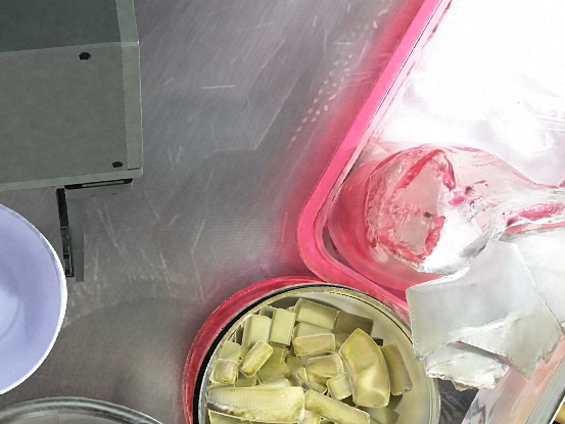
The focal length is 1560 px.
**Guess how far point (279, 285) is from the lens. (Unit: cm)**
89.6cm

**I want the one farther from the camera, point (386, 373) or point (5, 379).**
Point (386, 373)

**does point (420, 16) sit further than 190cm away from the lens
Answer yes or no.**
No

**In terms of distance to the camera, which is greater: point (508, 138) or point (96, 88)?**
Point (508, 138)

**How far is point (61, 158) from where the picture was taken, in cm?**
58.5cm

